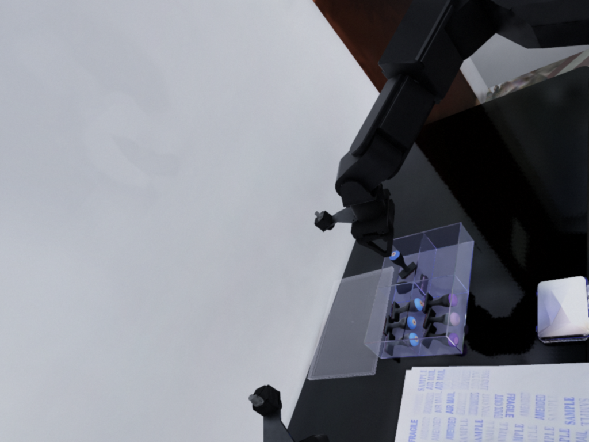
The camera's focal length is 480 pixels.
Q1. Find the depth of the black stamp @ 400,260. (Unit: cm)
A1. 91.5 cm

Q2. Find the depth of the spot at 358,399. (Unit: cm)
A2. 82.7 cm

Q3. Find the depth of the spot at 516,115. (Unit: cm)
A3. 105.8 cm

Q4. Find the depth of the spot at 353,225. (Unit: cm)
A4. 84.3 cm

